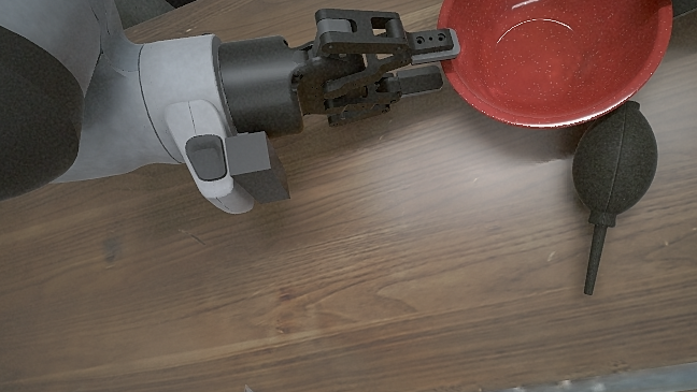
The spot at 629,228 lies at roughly 0.293 meters from the camera.
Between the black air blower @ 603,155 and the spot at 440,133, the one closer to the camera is the black air blower @ 603,155.
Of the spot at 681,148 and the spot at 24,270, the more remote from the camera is the spot at 24,270.
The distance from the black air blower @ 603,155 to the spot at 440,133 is 0.134 meters.
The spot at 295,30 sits 0.417 meters from the camera.
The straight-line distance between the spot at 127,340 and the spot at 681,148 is 0.552 meters.
